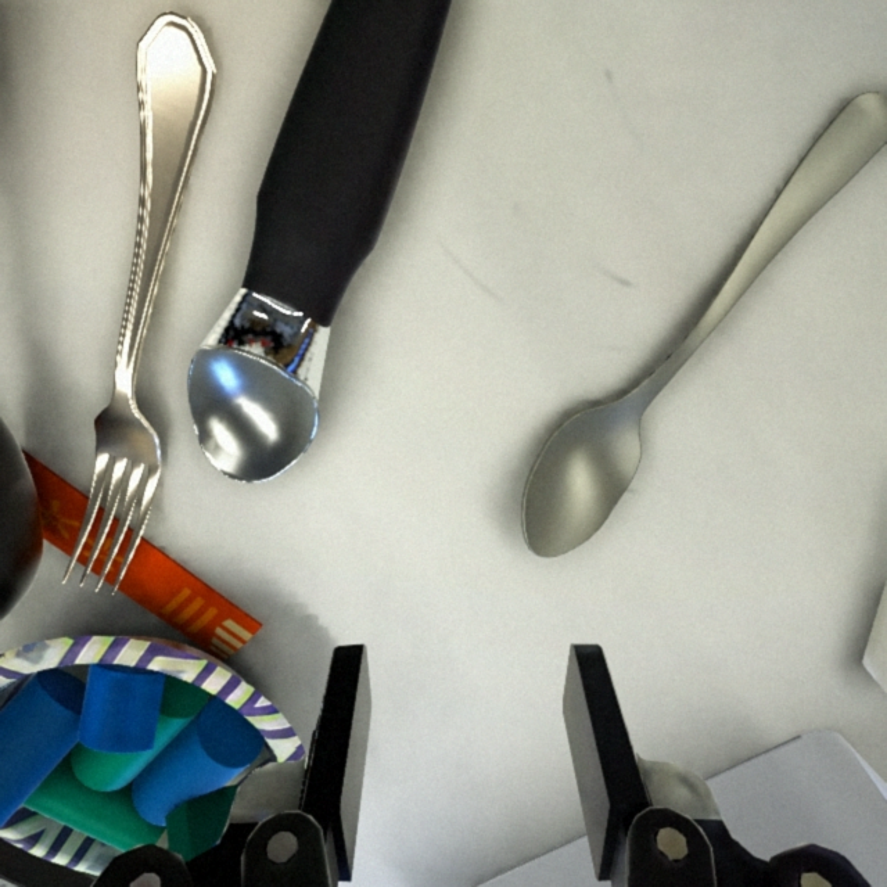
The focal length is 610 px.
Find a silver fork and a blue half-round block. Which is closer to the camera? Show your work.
Silver fork: at (173, 130), depth ≈ 18.3 cm
Blue half-round block: at (130, 704), depth ≈ 22.6 cm
Compare the depths: 18.3 < 22.6
Closer to the camera: silver fork
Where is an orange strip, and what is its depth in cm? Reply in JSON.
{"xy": [212, 614], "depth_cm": 25.8}
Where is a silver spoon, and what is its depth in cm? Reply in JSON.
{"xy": [550, 510], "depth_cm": 22.8}
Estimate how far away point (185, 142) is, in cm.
18.5
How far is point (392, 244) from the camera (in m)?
0.200
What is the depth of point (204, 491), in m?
0.238
